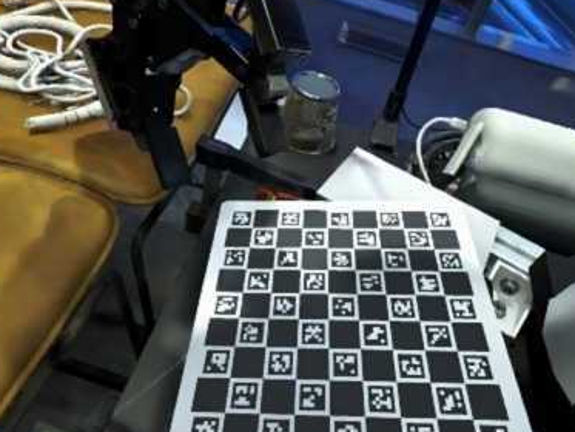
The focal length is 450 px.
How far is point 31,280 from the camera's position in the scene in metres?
0.367

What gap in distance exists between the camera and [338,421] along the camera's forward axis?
265mm

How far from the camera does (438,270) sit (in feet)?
1.078

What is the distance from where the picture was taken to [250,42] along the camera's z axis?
234 millimetres

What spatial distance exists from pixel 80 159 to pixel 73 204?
0.054 meters

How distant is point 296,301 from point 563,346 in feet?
0.577

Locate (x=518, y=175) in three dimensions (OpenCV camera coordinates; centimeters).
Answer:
(22.4, -4.2, 43.1)

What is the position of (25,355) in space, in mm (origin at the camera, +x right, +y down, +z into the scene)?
(-192, 100, 349)

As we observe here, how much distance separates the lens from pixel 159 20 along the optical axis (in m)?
0.240

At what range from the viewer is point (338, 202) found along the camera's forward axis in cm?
38.0

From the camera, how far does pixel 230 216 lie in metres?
0.375

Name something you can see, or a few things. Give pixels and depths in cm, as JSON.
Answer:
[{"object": "tangled white cord", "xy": [45, 56], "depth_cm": 54.3}, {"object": "grey cup", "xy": [307, 130], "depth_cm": 48.6}]

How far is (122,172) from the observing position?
1.418 ft
